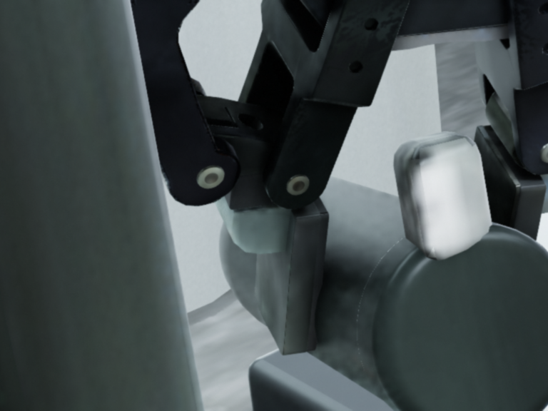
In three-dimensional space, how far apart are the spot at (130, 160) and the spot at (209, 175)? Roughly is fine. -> 17 centimeters.
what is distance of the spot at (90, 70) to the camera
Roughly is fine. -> 20 centimeters.
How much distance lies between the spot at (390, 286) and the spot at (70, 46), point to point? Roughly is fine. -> 18 centimeters.
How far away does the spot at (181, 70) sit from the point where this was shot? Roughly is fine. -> 37 centimeters.
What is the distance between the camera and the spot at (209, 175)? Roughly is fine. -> 38 centimeters.
